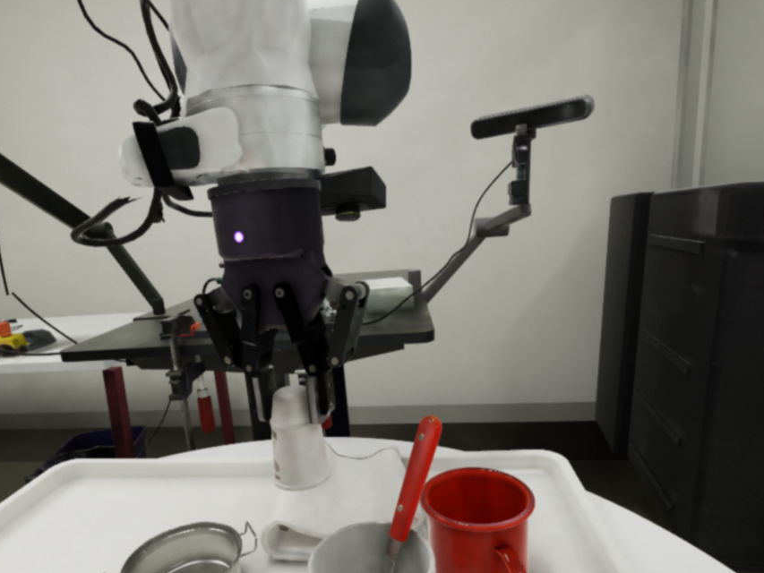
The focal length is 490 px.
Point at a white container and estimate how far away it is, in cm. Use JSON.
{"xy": [301, 439], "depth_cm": 35.9}
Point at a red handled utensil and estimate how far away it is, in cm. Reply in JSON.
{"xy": [430, 423], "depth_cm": 33.7}
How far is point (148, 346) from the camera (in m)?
0.76
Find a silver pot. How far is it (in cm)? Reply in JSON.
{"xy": [158, 568], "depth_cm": 45.1}
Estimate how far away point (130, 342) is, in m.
0.81
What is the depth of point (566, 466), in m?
0.54
